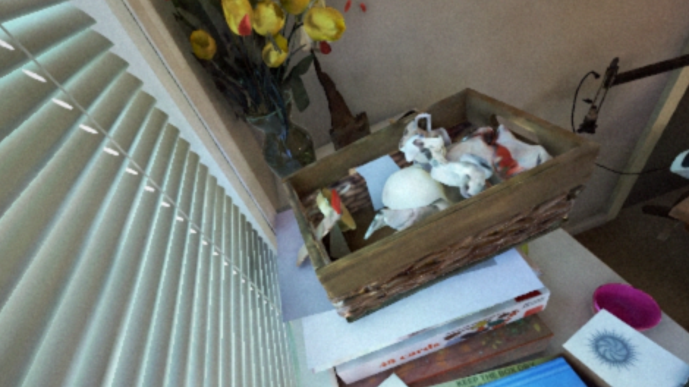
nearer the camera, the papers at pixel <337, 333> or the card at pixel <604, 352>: card
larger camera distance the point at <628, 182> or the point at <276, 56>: point at <628, 182>
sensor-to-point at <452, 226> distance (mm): 308
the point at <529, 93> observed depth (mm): 1006
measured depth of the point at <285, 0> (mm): 446
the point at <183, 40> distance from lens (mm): 506
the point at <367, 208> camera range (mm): 497
